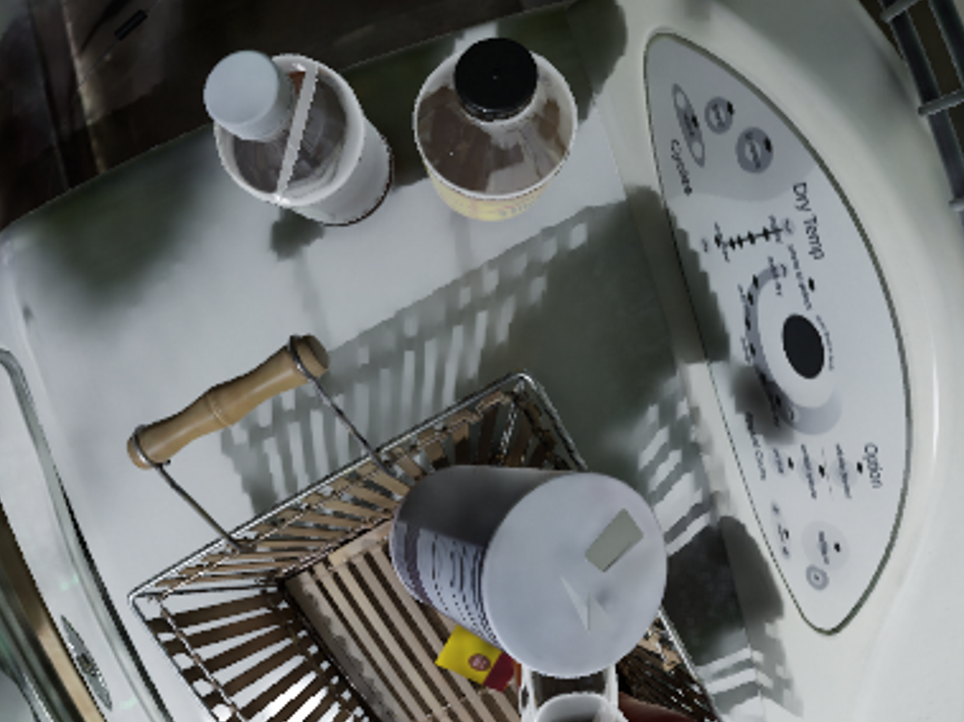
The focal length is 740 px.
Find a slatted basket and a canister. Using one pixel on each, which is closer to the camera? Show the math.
Slatted basket: pixel (370, 644), depth ≈ 46.1 cm
Canister: pixel (586, 558), depth ≈ 29.0 cm
Depths: 29.0 < 46.1
Closer to the camera: canister
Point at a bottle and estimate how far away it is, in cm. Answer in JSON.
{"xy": [502, 184], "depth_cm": 29.0}
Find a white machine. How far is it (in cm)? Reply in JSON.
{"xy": [44, 507], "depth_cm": 46.6}
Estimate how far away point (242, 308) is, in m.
0.430
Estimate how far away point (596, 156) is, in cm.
42.5
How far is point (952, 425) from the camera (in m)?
0.302
